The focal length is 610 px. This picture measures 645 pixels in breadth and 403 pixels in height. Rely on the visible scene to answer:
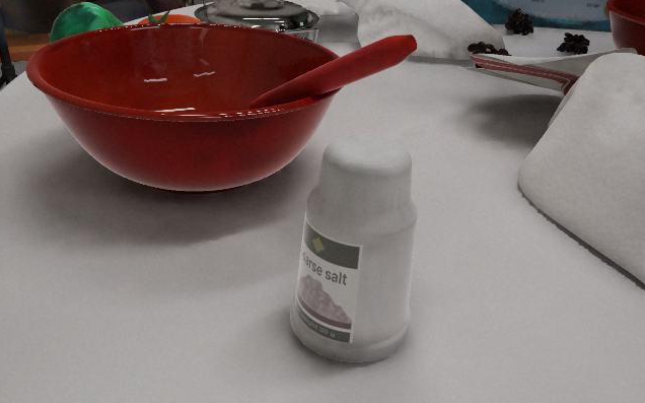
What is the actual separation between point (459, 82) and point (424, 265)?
0.269 metres

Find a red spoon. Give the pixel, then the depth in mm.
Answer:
(345, 69), 263 mm

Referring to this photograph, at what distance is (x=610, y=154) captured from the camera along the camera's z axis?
0.295 metres

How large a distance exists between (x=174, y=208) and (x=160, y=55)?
127mm

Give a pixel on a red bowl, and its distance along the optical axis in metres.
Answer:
(160, 102), 0.377 metres

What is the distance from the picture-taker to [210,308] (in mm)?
235

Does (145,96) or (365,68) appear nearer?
(365,68)

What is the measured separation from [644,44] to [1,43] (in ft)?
5.714

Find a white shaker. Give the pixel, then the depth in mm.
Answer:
(379, 223), 192 mm

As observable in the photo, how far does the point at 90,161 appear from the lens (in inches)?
13.15

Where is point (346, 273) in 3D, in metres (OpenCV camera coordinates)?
(0.008, 0.023, 0.198)

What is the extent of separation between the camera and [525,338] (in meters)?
0.231

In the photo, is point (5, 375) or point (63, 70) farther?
point (63, 70)

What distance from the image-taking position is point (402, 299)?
21.2cm

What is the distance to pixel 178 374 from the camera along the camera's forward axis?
0.670 ft

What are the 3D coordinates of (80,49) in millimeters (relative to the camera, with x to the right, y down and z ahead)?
(-135, -85, 339)

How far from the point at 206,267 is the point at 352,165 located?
99 millimetres

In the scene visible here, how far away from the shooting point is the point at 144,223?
0.929 ft

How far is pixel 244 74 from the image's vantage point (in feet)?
1.267

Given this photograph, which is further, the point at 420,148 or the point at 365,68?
the point at 420,148
